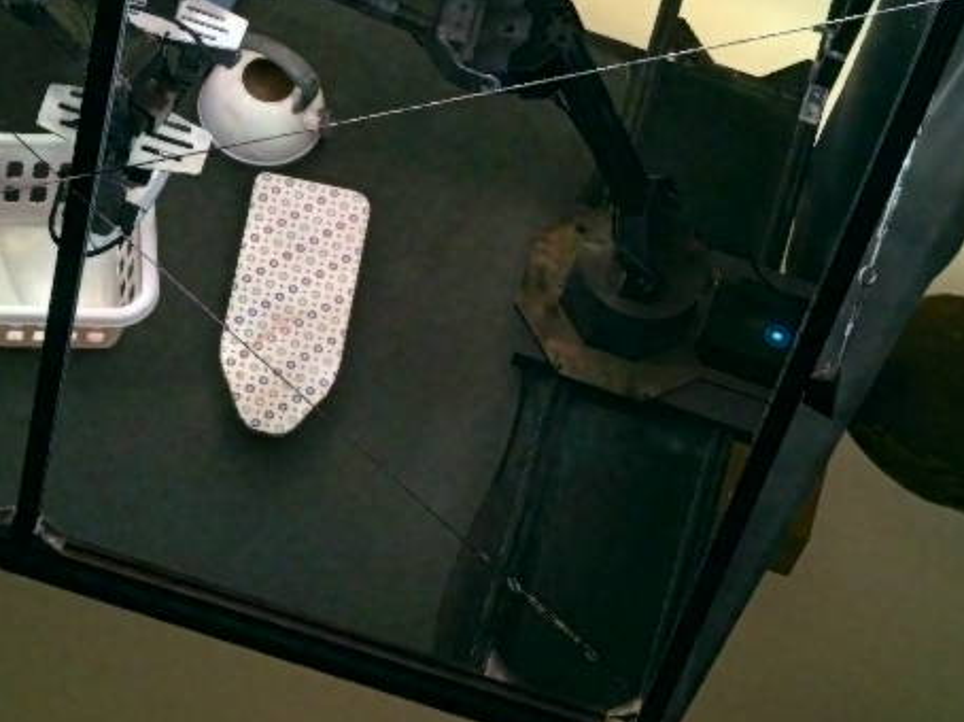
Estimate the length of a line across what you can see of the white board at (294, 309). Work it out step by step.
Actual size ≈ 11.5 cm
Opposite edges: (229, 296), (348, 321)
Size in the image = √((348 − 229)² + (321 − 296)²) = 122 px
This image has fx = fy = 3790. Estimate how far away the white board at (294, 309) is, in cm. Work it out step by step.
Depth = focal length × actual size / size in the image = 3790 × 11.5 / 122 = 357.3 cm
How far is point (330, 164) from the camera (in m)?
3.71
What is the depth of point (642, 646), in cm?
352.2
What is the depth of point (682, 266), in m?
3.59
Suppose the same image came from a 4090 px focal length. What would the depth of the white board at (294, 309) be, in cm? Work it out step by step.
Depth = focal length × actual size / size in the image = 4090 × 11.5 / 122 = 385.5 cm
